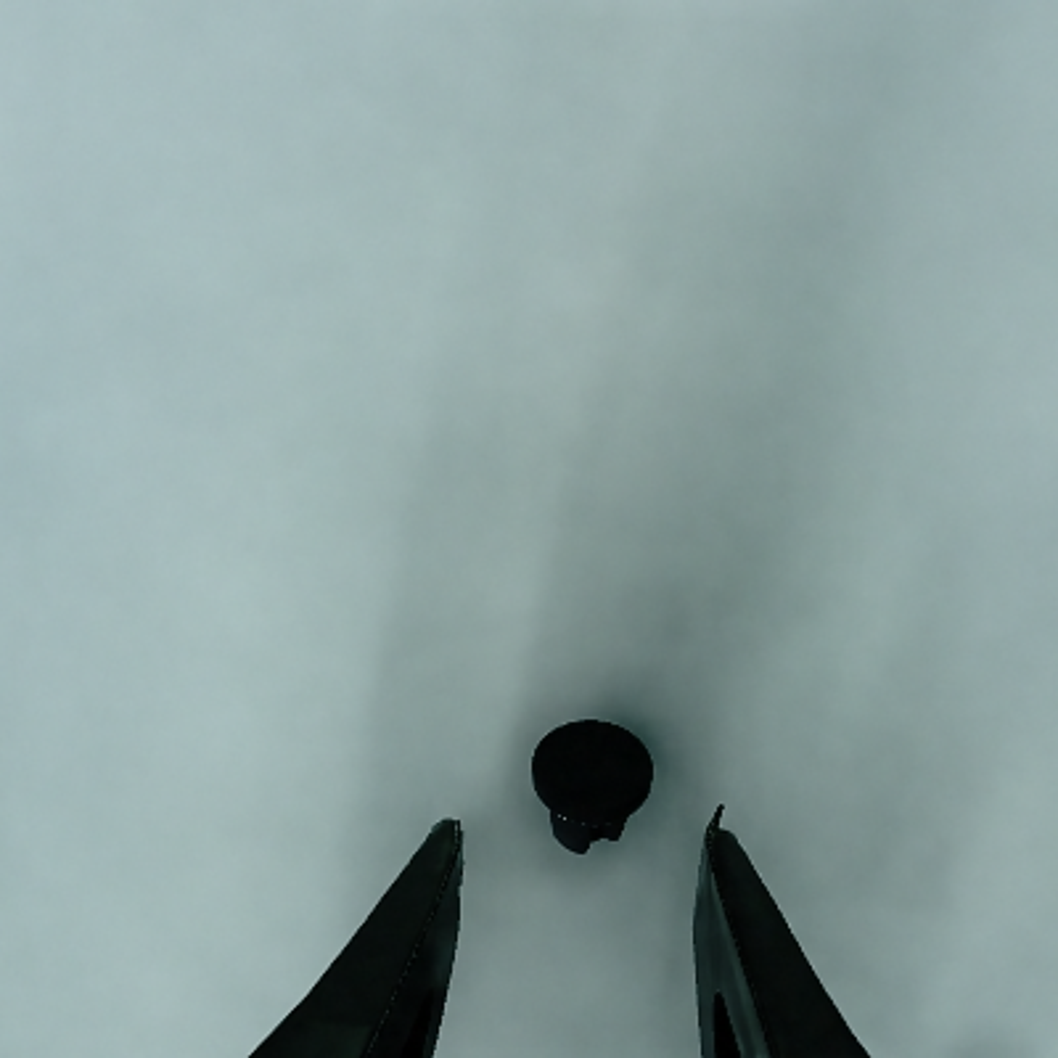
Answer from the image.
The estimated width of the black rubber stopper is 18 millimetres.
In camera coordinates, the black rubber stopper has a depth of 97 millimetres.
